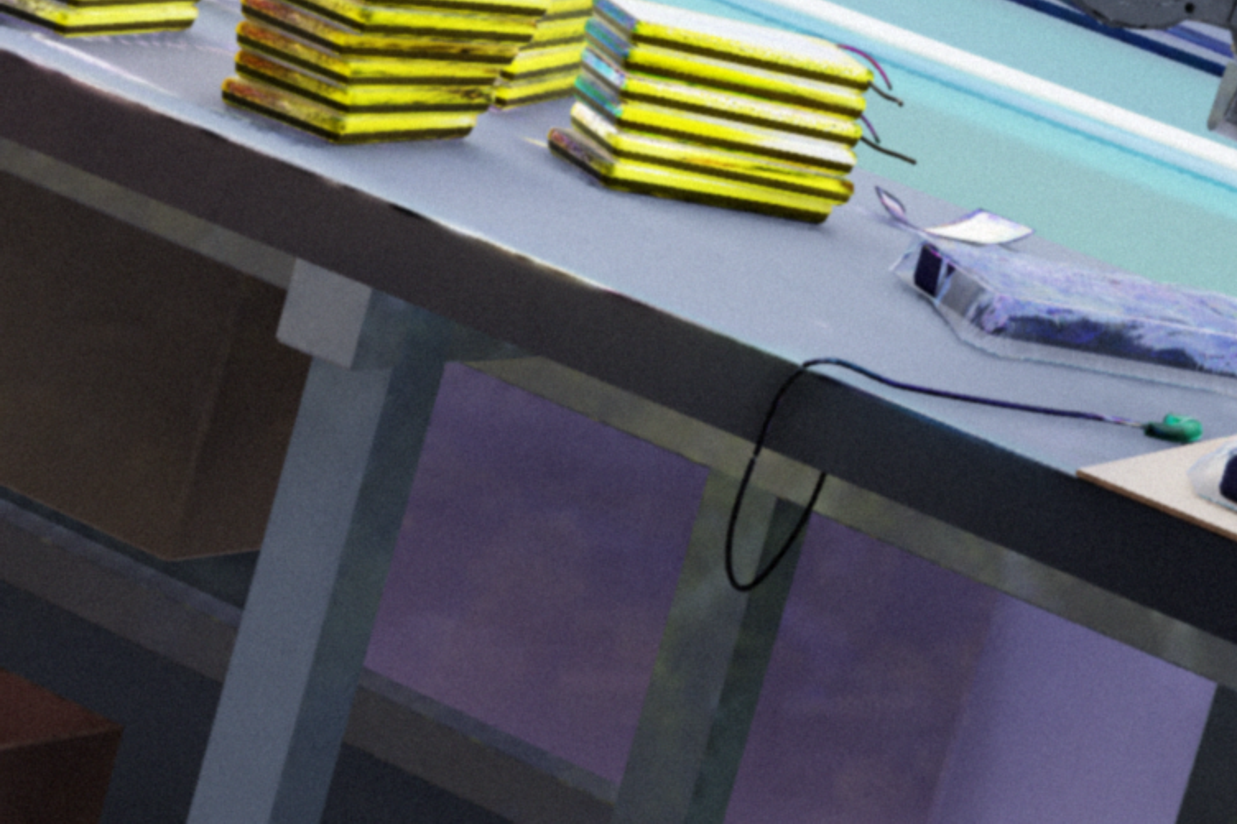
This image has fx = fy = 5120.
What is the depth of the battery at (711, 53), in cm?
217.5
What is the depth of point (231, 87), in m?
2.072
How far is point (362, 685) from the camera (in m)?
3.304
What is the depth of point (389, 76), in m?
2.069
